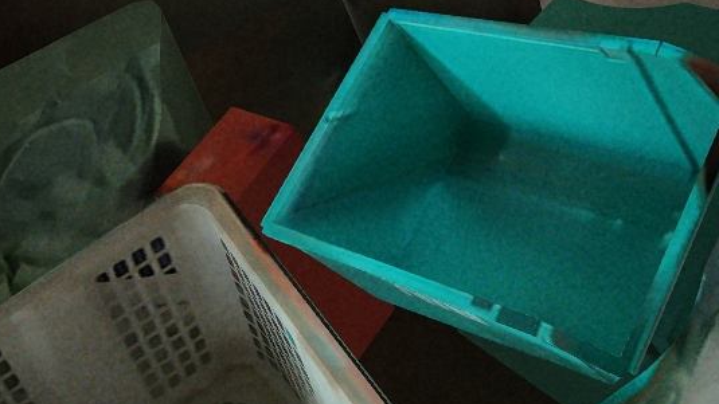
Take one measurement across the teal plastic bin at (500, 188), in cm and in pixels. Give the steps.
Actual size ≈ 18.1 cm
Edges: (444, 323), (555, 28)
Apparent size = sqrt((555 - 444)^2 + (323 - 28)^2) = 315 px
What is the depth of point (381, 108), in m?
0.638
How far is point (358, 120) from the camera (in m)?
0.627
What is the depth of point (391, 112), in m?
0.645
